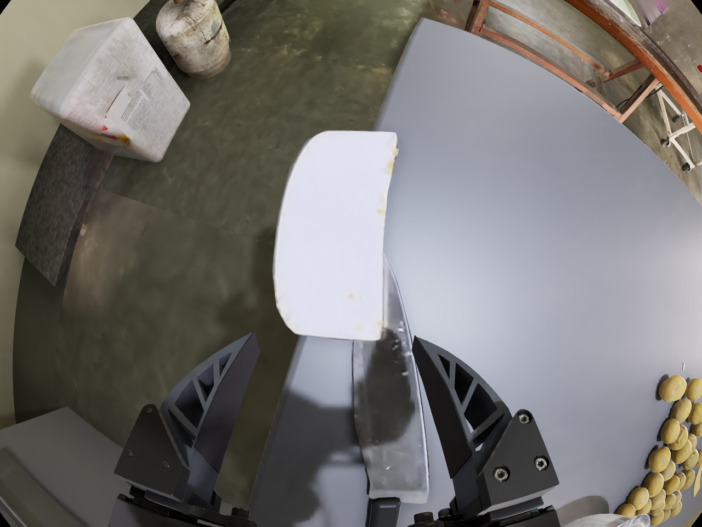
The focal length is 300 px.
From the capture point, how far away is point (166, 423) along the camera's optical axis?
85mm

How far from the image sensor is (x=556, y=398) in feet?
0.60

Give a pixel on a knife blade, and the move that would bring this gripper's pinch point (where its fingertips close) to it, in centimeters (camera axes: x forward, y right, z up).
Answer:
(405, 464), offset (2.7, 4.5, -9.8)

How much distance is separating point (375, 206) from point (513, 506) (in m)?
0.17

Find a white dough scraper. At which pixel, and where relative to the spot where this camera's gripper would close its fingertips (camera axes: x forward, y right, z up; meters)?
(329, 211), offset (0.047, -0.006, 0.074)

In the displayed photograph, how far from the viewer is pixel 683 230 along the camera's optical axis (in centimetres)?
21.5

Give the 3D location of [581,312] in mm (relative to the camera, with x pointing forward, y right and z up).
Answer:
(193, 193, -41)

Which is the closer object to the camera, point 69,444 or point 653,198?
point 653,198

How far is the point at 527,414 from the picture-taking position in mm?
84

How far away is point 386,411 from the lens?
17.5 centimetres

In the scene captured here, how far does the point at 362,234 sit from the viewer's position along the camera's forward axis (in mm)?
187

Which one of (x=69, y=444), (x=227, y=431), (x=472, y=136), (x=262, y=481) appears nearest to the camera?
(x=227, y=431)

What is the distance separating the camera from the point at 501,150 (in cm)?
20.4

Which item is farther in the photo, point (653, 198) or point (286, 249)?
point (653, 198)

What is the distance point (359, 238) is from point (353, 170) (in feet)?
0.16

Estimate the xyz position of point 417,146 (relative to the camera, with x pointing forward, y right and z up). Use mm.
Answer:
(200, 48, 85)

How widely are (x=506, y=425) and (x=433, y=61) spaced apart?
0.878ft

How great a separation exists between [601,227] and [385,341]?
226 millimetres

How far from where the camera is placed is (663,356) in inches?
7.62
